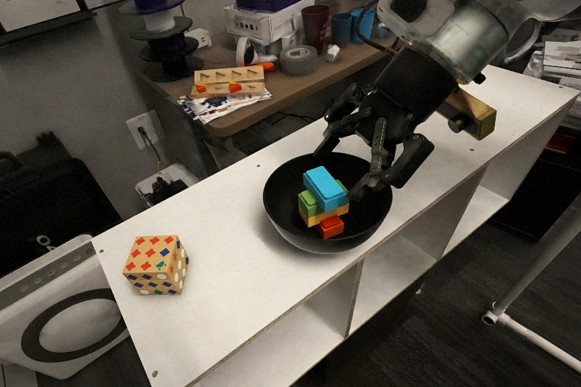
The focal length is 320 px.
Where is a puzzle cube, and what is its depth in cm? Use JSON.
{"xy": [169, 259], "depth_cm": 39.6}
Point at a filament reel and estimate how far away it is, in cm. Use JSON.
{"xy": [184, 64], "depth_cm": 109.7}
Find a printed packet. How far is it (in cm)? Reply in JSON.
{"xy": [204, 110], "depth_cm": 89.4}
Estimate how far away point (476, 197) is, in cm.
86.7
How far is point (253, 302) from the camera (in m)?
0.407
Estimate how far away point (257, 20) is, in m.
0.989
